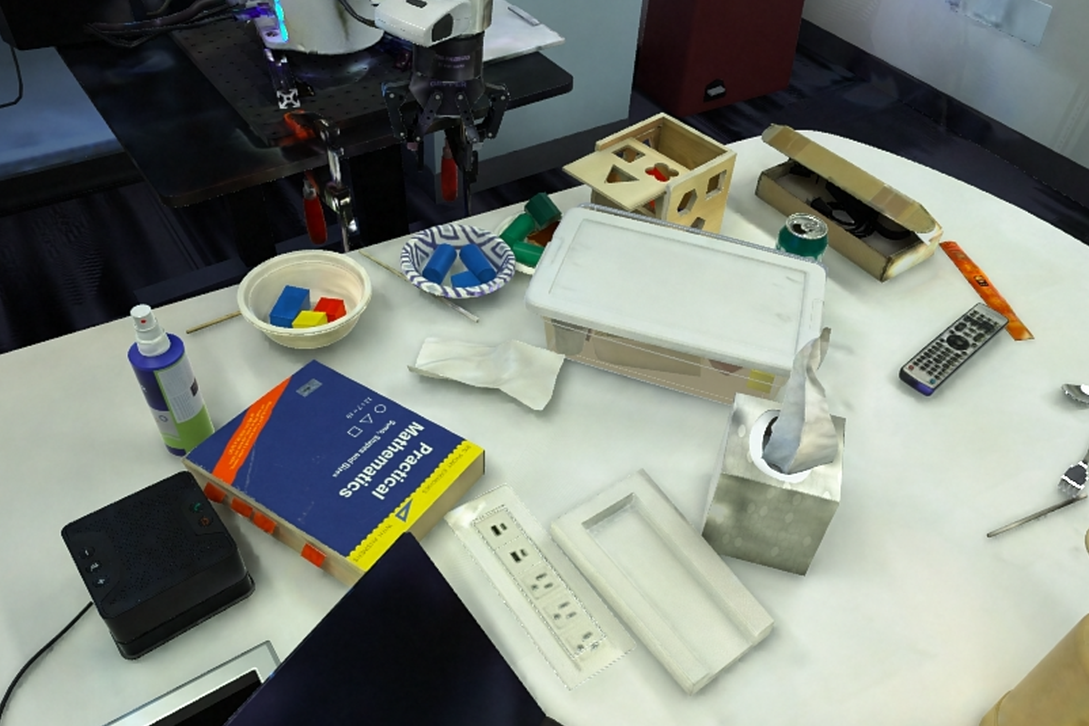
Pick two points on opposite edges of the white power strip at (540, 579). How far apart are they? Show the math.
Actual span ≈ 7.9 cm
Edges: (506, 605), (568, 560)
Span in pixels = sqrt((568 - 506)^2 + (605 - 560)^2) = 77 px
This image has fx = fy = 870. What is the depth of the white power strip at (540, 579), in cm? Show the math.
Distance = focal length * actual span / span in pixels = 870 * 7.9 / 77 = 89.3 cm
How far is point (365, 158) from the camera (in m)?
1.244
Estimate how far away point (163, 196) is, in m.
1.017
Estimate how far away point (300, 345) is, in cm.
102.5
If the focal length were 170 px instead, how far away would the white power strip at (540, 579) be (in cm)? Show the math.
Distance = focal length * actual span / span in pixels = 170 * 7.9 / 77 = 17.4 cm
